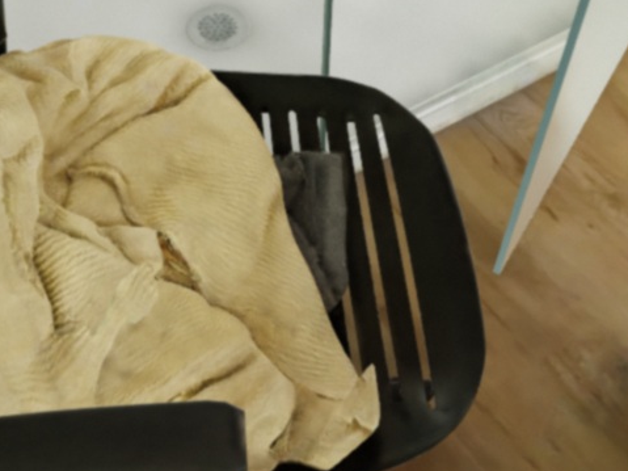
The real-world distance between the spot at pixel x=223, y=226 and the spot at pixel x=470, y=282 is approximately 8.1 inches.
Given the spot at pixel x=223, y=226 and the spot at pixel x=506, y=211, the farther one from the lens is the spot at pixel x=506, y=211.
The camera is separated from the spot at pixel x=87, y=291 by 27.9 inches.
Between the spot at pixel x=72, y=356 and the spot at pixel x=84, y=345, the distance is 0.6 inches.
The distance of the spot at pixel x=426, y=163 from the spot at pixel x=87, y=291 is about 13.0 inches.
